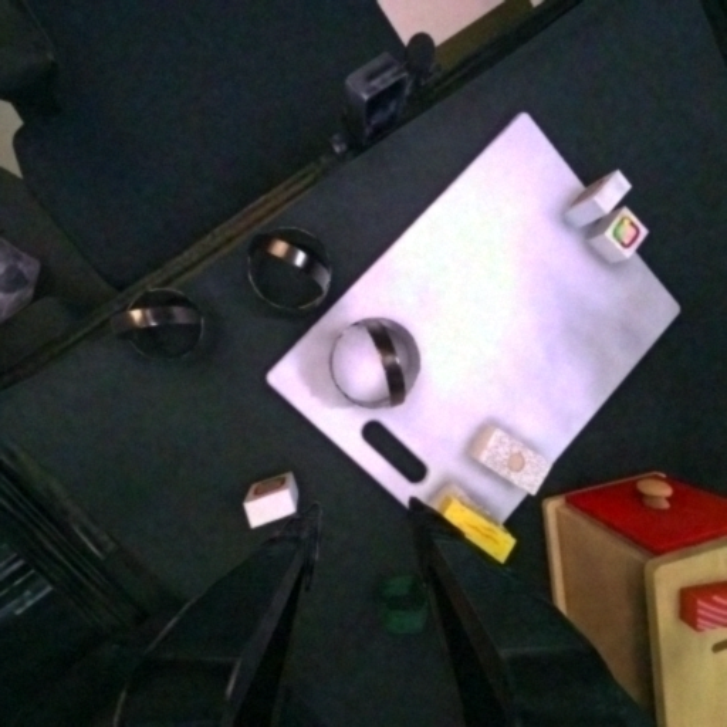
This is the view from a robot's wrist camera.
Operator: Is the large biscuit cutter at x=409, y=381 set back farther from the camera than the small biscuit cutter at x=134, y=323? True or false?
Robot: true
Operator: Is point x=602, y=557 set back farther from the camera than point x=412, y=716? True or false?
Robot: false
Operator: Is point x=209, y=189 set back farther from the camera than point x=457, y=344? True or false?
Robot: true
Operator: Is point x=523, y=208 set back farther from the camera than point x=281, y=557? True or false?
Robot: true
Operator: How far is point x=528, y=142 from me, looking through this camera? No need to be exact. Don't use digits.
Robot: thirty-one centimetres
